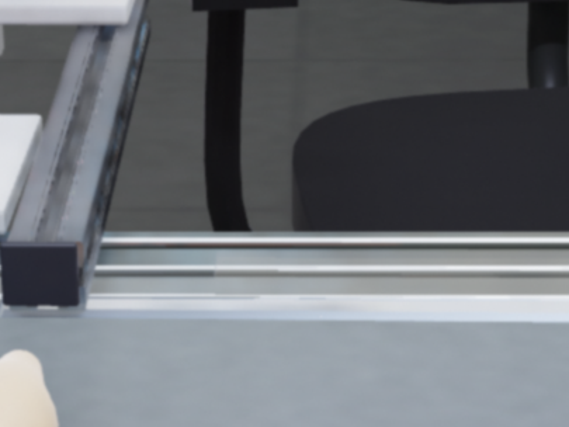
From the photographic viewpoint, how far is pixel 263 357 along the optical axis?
0.90 m

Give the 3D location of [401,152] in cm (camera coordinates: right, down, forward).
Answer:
(9.0, -4.7, 189.7)

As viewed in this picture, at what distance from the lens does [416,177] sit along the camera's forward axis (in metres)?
1.85

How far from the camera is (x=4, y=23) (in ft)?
3.88

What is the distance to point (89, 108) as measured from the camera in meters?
1.10

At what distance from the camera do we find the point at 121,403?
86.3 centimetres

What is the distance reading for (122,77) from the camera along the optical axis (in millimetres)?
1111

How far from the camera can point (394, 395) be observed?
0.87 metres

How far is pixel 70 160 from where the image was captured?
3.403ft

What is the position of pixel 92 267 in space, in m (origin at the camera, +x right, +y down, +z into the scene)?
(-0.076, 0.021, 0.965)

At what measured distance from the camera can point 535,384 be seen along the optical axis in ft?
2.88

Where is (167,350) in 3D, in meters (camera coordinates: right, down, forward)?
(-0.043, 0.051, 0.903)
